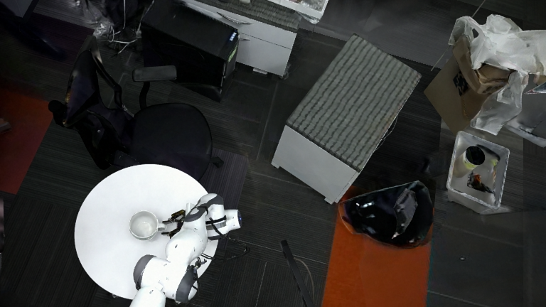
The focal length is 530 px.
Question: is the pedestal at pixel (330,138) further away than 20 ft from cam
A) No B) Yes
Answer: A)

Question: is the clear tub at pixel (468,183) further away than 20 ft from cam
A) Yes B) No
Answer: B)

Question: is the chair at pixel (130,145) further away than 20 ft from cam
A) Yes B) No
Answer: B)

